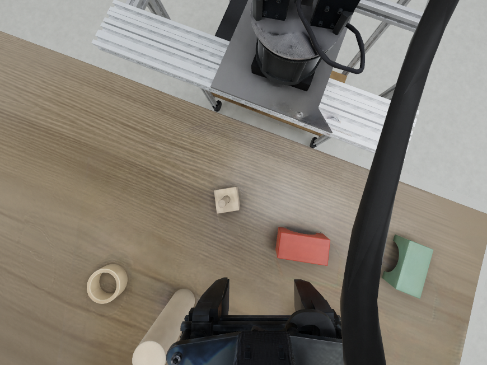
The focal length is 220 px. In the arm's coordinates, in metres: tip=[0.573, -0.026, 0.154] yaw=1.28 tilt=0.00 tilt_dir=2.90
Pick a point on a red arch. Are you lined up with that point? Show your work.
Red arch: at (317, 244)
Spot straight below the gripper: (261, 247)
Offset right in the picture ~ 0.067 m
Offset up in the picture ~ 0.013 m
Picture right, in the arm's axes = (cos(yaw), sin(yaw)) = (cos(1.28), sin(1.28)) = (0.287, 0.958)
Picture up, in the arm's axes = (-sin(yaw), cos(yaw)) = (-0.958, 0.287)
Move = offset right * picture right + offset up * picture up = 0.067 * (0.287, 0.958) + 0.013 * (-0.958, 0.287) = (0.007, 0.068) m
Goal = tip + move = (0.573, -0.026) + (0.007, 0.068) = (0.580, 0.042) m
Length of the move = sqrt(0.007**2 + 0.068**2) = 0.068 m
Lined up (within 0.02 m)? 0.068 >= 0.02, so no
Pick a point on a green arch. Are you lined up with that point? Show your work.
Green arch: at (408, 274)
Spot straight below the gripper: (261, 247)
Offset right in the picture ~ 0.174 m
Offset up in the picture ~ -0.021 m
Picture right, in the arm's axes = (cos(yaw), sin(yaw)) = (cos(1.28), sin(1.28)) = (0.287, 0.958)
Picture up, in the arm's axes = (-sin(yaw), cos(yaw)) = (-0.958, 0.287)
Move = offset right * picture right + offset up * picture up = 0.174 * (0.287, 0.958) + (-0.021) * (-0.958, 0.287) = (0.070, 0.161) m
Goal = tip + move = (0.573, -0.026) + (0.070, 0.161) = (0.643, 0.135) m
Length of the move = sqrt(0.070**2 + 0.161**2) = 0.176 m
Lined up (within 0.02 m)? 0.176 >= 0.02, so no
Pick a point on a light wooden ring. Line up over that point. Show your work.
Light wooden ring: at (101, 298)
Spot straight below the gripper: (261, 247)
Offset right in the picture ~ -0.198 m
Offset up in the picture ~ -0.057 m
Picture right, in the arm's axes = (cos(yaw), sin(yaw)) = (cos(1.28), sin(1.28)) = (0.287, 0.958)
Picture up, in the arm's axes = (-sin(yaw), cos(yaw)) = (-0.958, 0.287)
Move = offset right * picture right + offset up * picture up = -0.198 * (0.287, 0.958) + (-0.057) * (-0.958, 0.287) = (-0.002, -0.206) m
Goal = tip + move = (0.573, -0.026) + (-0.002, -0.206) = (0.571, -0.232) m
Length of the move = sqrt((-0.002)**2 + (-0.206)**2) = 0.206 m
Lined up to begin with (within 0.02 m)? 0.206 >= 0.02, so no
